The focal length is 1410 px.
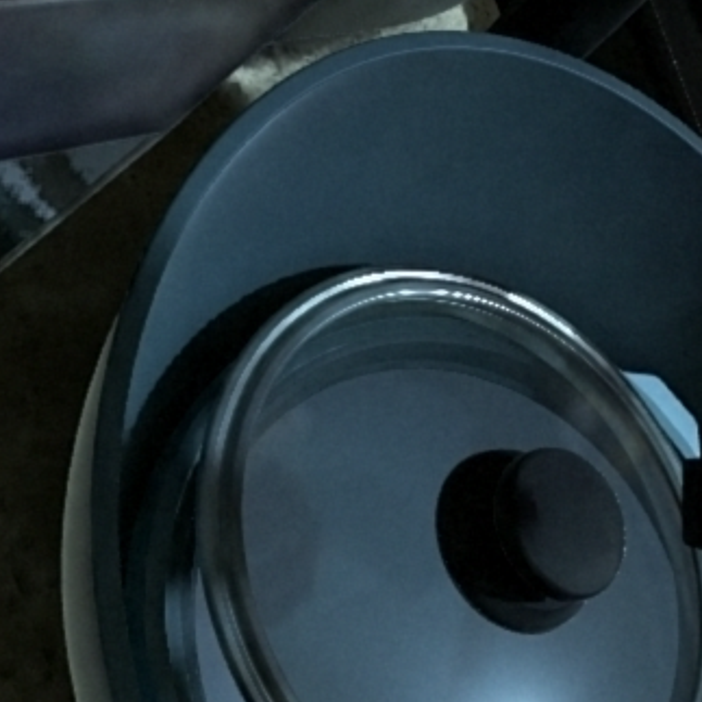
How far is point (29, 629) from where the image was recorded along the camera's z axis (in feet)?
1.316

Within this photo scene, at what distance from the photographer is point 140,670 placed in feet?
1.231

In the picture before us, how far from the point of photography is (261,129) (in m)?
0.343

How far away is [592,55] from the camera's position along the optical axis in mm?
563

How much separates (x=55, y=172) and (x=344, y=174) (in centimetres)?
26.8

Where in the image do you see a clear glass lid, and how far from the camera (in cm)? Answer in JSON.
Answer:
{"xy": [390, 464], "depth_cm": 39.6}

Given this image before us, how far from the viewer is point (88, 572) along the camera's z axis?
0.957 feet

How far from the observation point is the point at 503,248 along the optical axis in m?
0.468

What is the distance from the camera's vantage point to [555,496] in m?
0.386

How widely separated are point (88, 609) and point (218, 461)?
9.2 cm

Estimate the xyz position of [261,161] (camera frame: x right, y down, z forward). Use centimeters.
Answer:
(-2.2, -4.8, 37.5)

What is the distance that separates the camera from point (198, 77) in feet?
0.486

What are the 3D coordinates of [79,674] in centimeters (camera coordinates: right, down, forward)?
(-5.8, 6.9, 30.5)
